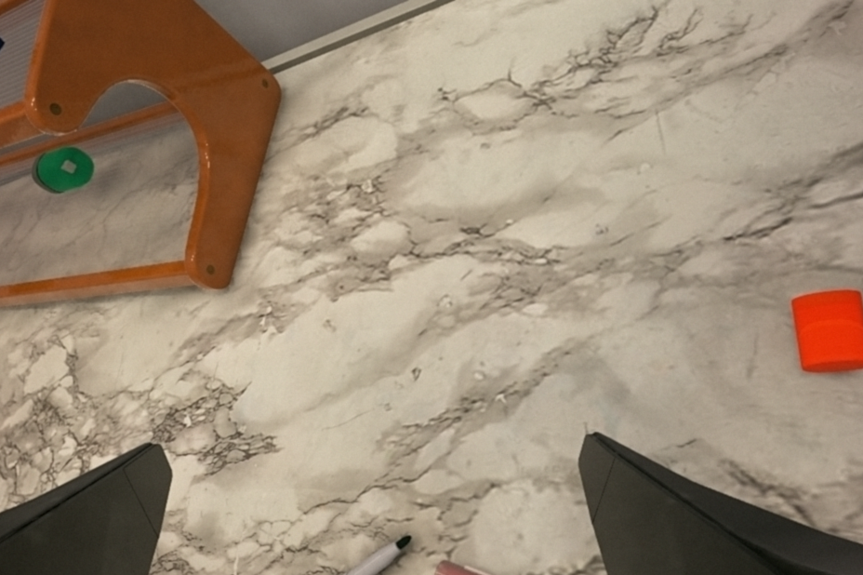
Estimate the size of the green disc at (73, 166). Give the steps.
Actual span ≈ 4.7 cm
Endpoints: (40, 177), (92, 160)
Apparent span = √((92 - 40)² + (177 - 160)²) = 55 px
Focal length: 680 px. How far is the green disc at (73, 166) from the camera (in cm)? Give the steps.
Depth = focal length × actual span / apparent span = 680 × 4.7 / 55 = 58.1 cm
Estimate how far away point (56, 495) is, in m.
0.10
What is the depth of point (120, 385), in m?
0.53
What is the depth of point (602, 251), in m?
0.36
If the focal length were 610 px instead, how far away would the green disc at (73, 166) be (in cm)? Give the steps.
Depth = focal length × actual span / apparent span = 610 × 4.7 / 55 = 52.1 cm
